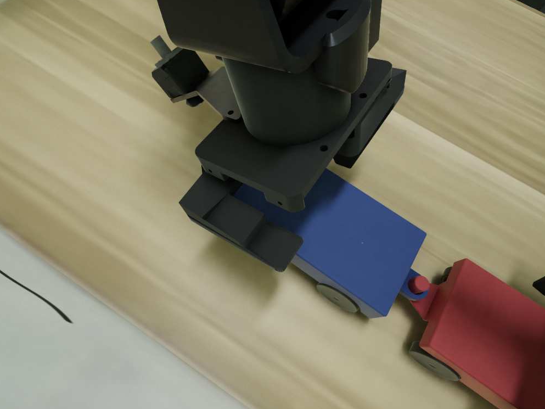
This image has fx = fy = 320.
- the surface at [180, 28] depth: 11.4 cm.
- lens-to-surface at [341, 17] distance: 11.4 cm.
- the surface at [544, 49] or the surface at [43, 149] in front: The surface at [43, 149].
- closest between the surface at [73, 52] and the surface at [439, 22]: The surface at [73, 52].
